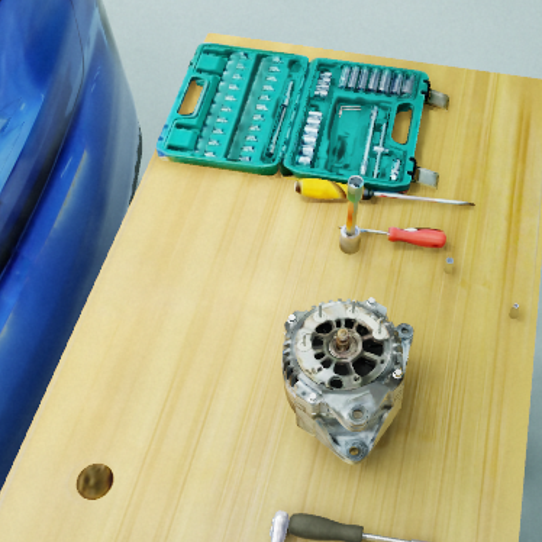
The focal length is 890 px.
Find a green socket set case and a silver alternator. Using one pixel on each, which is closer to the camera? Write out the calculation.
Green socket set case: at (222, 113), depth ≈ 139.6 cm
Silver alternator: at (339, 354), depth ≈ 100.8 cm
Compare the depths: 100.8 < 139.6
Closer: silver alternator
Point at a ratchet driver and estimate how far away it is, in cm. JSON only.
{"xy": [326, 529], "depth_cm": 99.2}
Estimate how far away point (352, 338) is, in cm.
102.0
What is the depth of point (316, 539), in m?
1.00
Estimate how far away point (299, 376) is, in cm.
99.2
